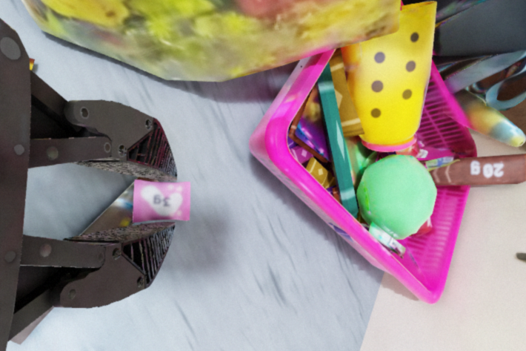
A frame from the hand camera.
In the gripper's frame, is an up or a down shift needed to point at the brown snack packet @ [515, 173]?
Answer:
Up
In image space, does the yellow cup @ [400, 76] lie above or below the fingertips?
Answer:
Above
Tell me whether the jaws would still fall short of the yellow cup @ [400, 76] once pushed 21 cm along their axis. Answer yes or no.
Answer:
No
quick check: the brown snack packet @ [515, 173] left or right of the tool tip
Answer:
Right
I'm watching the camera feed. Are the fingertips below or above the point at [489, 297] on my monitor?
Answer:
Above
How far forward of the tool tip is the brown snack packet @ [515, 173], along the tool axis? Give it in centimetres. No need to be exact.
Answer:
21 cm
